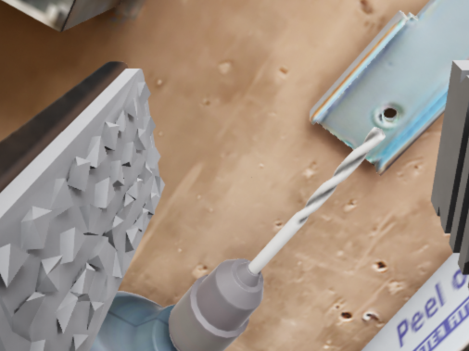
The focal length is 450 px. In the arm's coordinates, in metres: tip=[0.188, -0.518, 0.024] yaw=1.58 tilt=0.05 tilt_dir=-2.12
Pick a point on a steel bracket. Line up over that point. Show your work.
Steel bracket: pixel (449, 20)
Spot straight below the gripper: (312, 1)
Offset right in the picture ≈ 0.050 m
Offset up in the picture ≈ -0.006 m
Picture right, in the arm's axes = (cos(yaw), sin(yaw)) = (cos(1.58), sin(1.58)) = (-0.009, 1.000)
Picture up, in the arm's axes = (-sin(yaw), cos(yaw)) = (-1.000, -0.009)
Move = offset right · picture right + offset up · picture up = 0.050 · (-0.009, 1.000) + (-0.006) · (-1.000, -0.009) = (0.006, 0.050) m
New position = tip + move = (0.188, -0.518) + (0.006, 0.050) = (0.194, -0.468) m
Distance to move = √(0.006² + 0.050²) = 0.050 m
Lined up before moving (within 0.02 m)? 0.050 ≥ 0.02, so no
